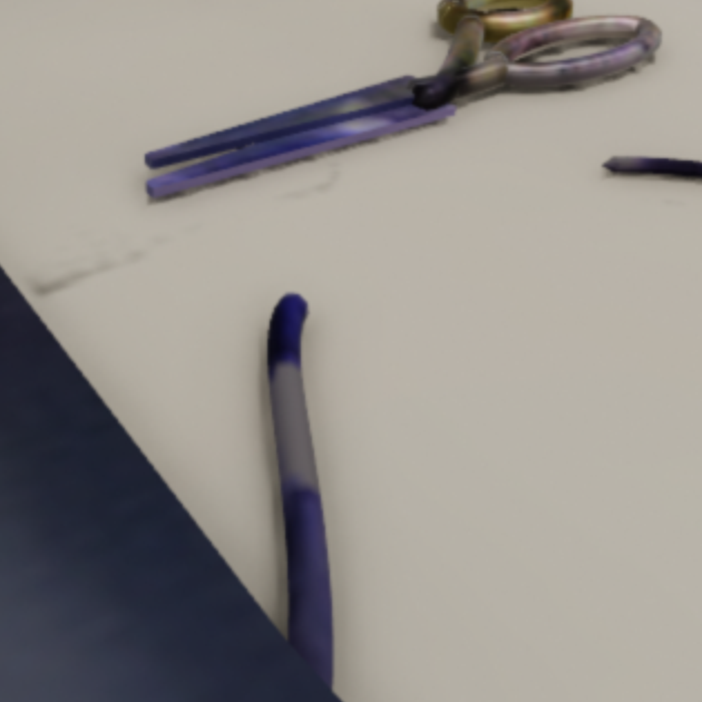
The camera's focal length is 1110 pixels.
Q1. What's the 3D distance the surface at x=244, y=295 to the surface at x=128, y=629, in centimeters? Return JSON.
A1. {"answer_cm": 12.1}

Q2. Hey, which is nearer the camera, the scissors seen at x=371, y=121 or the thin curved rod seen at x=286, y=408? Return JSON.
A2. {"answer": "thin curved rod"}

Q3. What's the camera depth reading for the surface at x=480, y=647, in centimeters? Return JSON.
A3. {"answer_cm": 19.5}

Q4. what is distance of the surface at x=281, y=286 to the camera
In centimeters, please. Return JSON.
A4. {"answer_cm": 27.8}

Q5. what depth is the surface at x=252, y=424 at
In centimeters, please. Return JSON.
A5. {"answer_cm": 23.5}

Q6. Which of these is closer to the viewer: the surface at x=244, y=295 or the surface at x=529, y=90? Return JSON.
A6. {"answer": "surface at x=244, y=295"}

